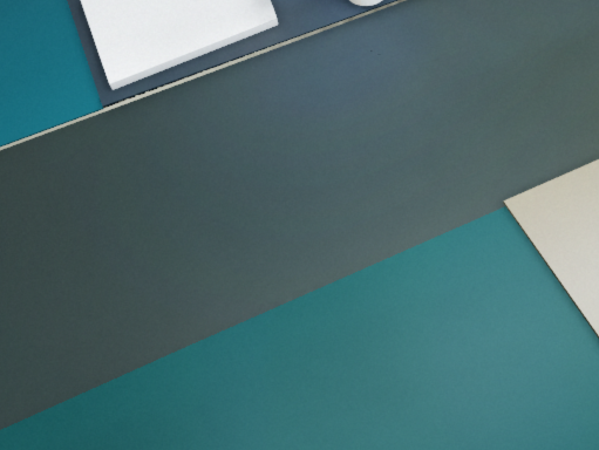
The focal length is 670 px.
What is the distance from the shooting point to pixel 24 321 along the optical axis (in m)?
0.733

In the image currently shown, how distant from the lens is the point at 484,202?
73.5 centimetres

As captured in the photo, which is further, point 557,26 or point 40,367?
point 557,26

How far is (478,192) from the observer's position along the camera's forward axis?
2.435 ft

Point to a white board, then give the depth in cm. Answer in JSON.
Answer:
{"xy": [205, 15], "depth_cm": 90.9}

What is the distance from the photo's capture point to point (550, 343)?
2.091 feet

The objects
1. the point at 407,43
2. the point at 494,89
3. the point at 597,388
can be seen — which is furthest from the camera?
the point at 407,43

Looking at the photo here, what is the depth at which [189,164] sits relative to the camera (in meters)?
0.812

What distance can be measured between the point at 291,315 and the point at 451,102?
337 millimetres

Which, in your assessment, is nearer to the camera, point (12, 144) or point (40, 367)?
point (40, 367)

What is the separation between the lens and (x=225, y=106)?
0.853m

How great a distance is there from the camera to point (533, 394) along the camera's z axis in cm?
61.6

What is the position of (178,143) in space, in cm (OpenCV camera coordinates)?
(-14.8, -10.1, 83.1)

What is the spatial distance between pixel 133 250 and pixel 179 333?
0.390 ft

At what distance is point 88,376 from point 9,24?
554mm

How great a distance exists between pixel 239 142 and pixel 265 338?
0.850 ft

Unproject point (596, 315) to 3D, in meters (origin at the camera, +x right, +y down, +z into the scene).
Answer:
(0.290, 0.089, 0.641)

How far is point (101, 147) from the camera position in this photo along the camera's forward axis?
84.3 cm
